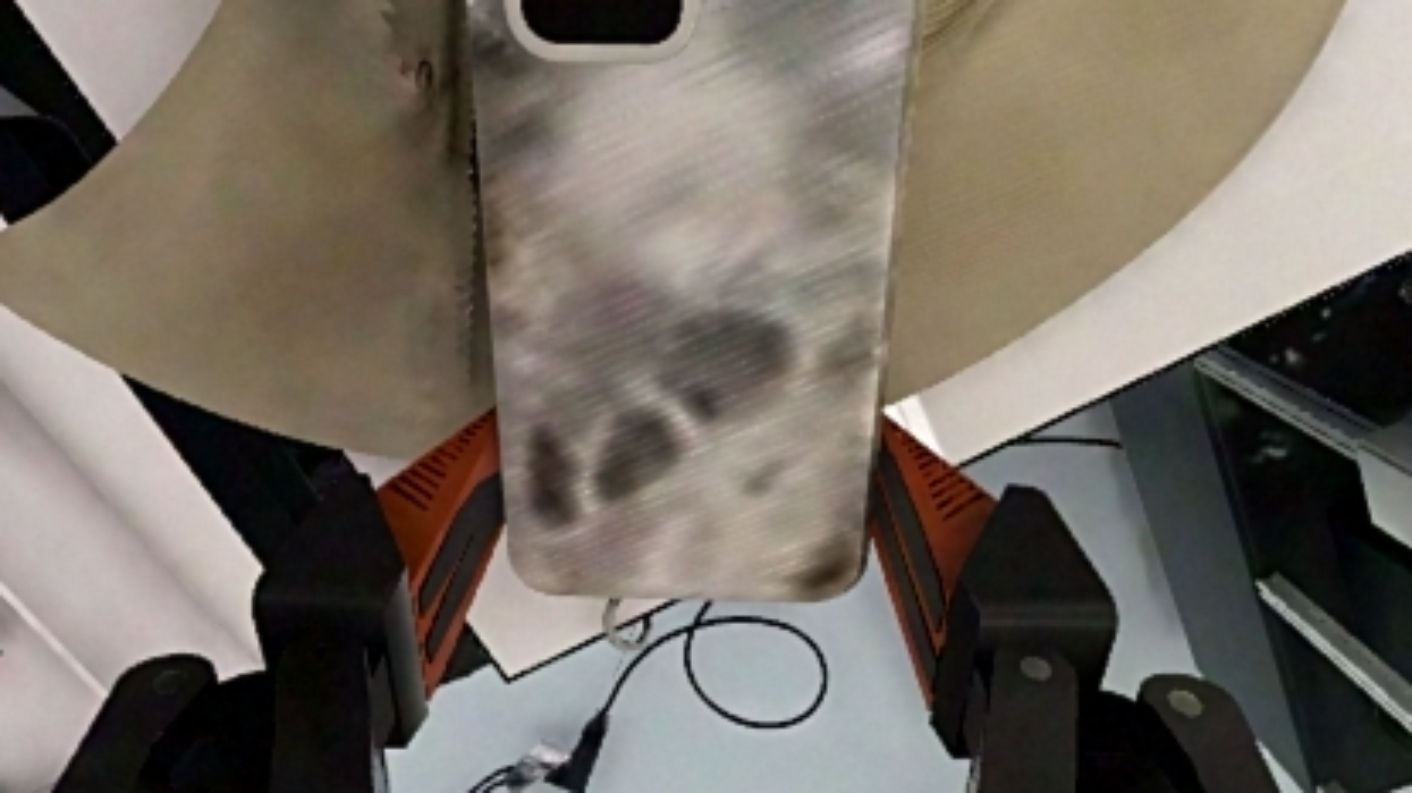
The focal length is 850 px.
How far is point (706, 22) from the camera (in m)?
0.149
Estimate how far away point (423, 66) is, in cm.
16.8
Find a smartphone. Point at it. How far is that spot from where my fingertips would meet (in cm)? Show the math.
Where the fingertips would meet: at (689, 446), depth ≈ 19.8 cm
Smartphone: at (726, 154), depth ≈ 15.7 cm
Ahead = object depth − fingertip depth = 15.7 − 19.8 = -4.1 cm
Right of the fingertips ≈ 0.7 cm
Down from the fingertips ≈ -5.9 cm
Total distance = √(ahead² + right² + down²) = √((-4.1)² + 0.7² + (-5.9)²) = 7.2 cm
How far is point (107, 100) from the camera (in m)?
0.208
